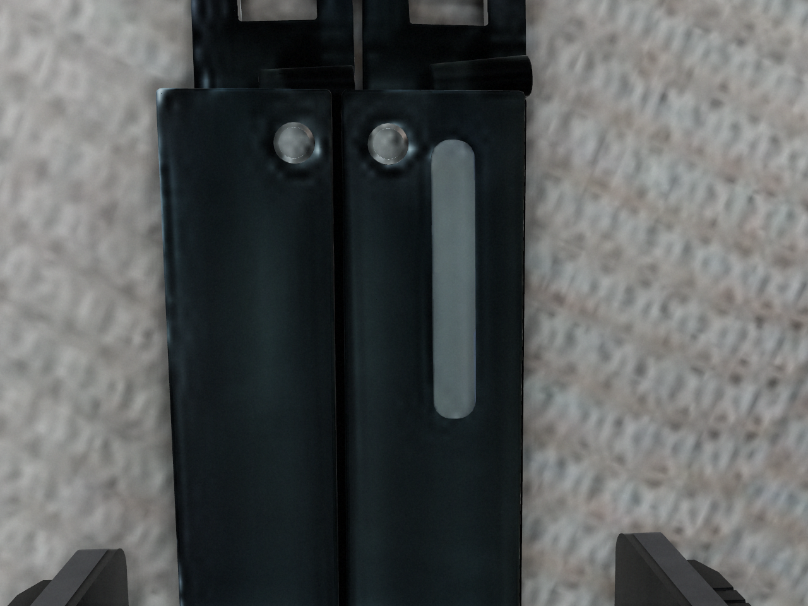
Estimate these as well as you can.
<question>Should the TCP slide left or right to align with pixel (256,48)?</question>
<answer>Left</answer>
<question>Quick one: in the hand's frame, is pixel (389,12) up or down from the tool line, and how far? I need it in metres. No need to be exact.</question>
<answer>0.10 metres up</answer>
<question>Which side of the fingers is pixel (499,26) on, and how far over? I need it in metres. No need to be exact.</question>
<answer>0.02 metres to the right</answer>
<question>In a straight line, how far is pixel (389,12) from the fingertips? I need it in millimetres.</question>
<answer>101 millimetres</answer>
